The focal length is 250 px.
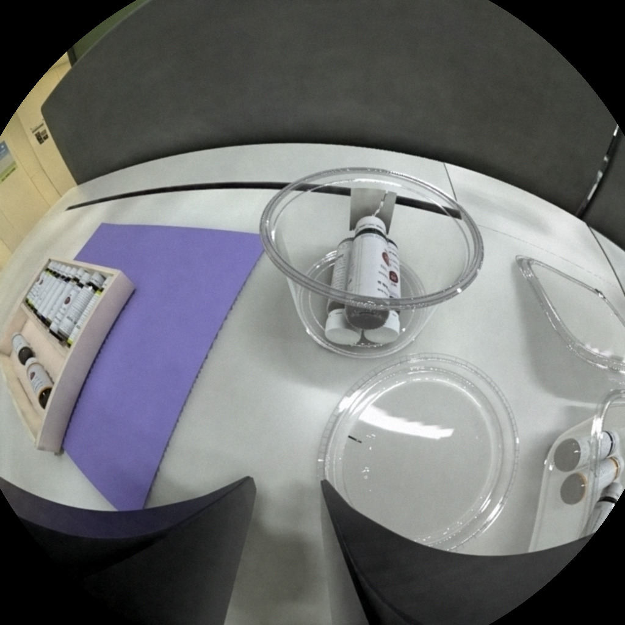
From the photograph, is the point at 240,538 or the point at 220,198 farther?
the point at 220,198

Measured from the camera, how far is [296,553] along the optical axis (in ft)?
0.291

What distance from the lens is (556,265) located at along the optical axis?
18.5cm

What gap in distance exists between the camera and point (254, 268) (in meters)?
0.198

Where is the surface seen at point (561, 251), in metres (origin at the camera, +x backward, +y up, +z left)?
(-0.198, 0.079, -0.325)

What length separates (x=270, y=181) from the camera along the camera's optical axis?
28.1 centimetres

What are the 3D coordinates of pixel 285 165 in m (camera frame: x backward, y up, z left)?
(-0.307, 0.209, 0.038)

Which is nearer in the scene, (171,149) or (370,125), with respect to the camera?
(370,125)

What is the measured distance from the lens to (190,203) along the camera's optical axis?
27.4 cm

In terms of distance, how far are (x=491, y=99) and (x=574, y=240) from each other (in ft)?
0.818

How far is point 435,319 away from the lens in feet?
0.531

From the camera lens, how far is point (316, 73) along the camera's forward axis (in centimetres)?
26.3

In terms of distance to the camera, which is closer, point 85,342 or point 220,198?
point 85,342

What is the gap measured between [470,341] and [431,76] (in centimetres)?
38.3

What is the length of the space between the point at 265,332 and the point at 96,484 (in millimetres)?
182

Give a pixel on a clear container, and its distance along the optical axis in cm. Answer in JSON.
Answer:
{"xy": [434, 254], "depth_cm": 15.1}

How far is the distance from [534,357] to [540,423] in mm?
53

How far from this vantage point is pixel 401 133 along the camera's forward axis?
319mm
